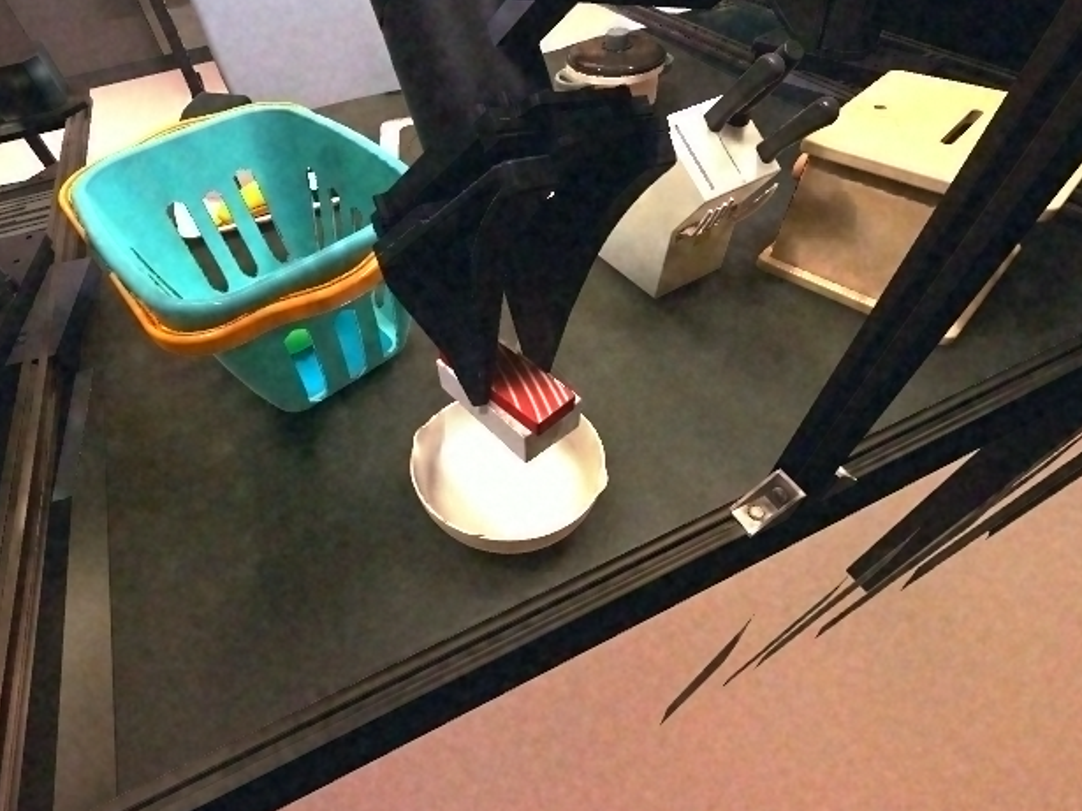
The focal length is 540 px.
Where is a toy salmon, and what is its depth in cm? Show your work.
Location: (530, 389)
Edges: (508, 414), (540, 369)
Span in pixels = √((540 - 508)² + (414 - 369)²) = 55 px
Physical span ≈ 2.7 cm
Depth = focal length · physical span / span in pixels = 540 · 2.7 / 55 = 26.5 cm
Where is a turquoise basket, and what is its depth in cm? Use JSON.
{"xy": [264, 305], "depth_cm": 28.9}
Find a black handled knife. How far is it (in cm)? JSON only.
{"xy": [759, 71], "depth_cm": 32.5}
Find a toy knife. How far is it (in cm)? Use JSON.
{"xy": [820, 118], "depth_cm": 32.4}
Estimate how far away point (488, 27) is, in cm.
19.0
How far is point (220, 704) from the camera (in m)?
0.280
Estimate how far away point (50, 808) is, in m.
0.258
